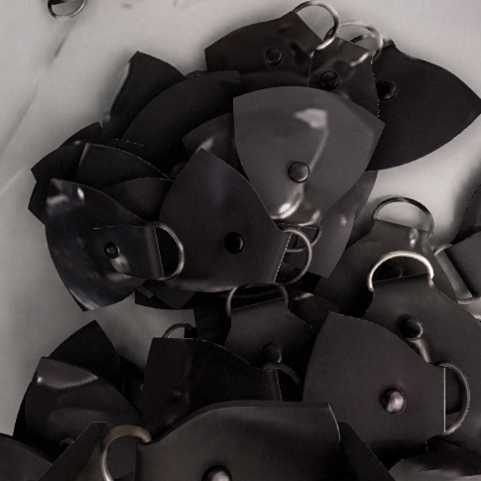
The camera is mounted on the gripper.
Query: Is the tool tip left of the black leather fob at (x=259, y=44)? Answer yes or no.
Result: Yes
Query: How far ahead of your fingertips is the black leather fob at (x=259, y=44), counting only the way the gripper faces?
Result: 4.2in
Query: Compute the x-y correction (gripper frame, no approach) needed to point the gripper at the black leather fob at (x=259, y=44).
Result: 0.7in right, then 4.3in up
